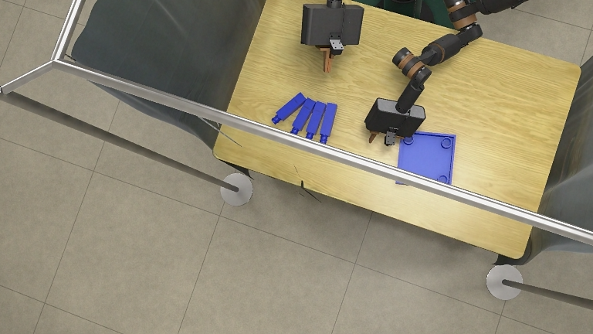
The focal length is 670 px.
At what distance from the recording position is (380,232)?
2710 mm

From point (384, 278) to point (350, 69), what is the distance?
0.998m

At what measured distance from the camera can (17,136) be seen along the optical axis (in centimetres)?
297.8

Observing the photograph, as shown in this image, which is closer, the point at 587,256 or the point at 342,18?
the point at 342,18

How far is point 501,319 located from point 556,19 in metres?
1.228

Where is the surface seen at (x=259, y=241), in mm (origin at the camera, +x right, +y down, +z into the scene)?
(-152, 309, 2771)

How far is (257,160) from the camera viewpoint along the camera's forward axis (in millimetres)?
2056

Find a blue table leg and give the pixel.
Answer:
(326,121)

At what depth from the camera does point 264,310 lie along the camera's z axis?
2.733 meters

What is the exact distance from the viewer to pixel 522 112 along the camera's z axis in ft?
6.450

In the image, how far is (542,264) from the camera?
260.9cm

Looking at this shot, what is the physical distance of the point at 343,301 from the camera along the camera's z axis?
269.5 cm

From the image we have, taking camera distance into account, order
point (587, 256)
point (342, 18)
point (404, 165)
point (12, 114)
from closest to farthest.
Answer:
point (342, 18)
point (404, 165)
point (587, 256)
point (12, 114)

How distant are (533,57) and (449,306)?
3.601 ft

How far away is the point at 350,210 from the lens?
107.73 inches

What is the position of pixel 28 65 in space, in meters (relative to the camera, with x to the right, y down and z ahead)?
(-1.208, -0.459, 3.014)

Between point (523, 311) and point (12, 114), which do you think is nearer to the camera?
point (523, 311)

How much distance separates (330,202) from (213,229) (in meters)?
0.507
